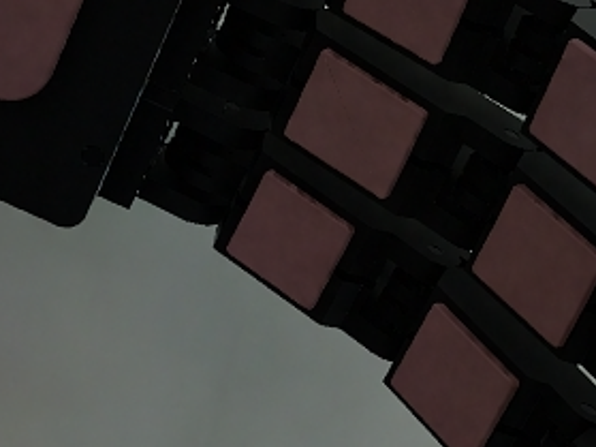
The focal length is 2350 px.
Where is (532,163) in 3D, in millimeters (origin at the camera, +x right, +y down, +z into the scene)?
(52, -13, 517)

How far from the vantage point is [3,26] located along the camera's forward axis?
1.732ft

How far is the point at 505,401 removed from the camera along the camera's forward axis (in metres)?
0.512

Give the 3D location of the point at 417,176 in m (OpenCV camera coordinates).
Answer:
(0.027, -0.011, 0.530)

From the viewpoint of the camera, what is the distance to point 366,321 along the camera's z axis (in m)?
0.549

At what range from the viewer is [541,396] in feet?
1.682

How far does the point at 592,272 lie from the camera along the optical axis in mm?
495

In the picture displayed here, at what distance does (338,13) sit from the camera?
53.0cm

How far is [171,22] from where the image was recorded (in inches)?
21.00

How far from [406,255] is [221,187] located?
5.1 cm

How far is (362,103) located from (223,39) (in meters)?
0.041

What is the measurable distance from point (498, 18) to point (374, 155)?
0.043 meters

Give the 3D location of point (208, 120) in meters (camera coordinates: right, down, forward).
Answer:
(-0.021, -0.024, 0.553)

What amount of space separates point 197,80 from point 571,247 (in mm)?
104

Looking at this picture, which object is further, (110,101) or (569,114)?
(110,101)

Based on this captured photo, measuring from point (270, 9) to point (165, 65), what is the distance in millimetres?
27

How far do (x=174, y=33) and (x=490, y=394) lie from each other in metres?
0.109

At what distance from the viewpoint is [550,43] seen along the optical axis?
0.511 m

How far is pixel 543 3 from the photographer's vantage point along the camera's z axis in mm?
510
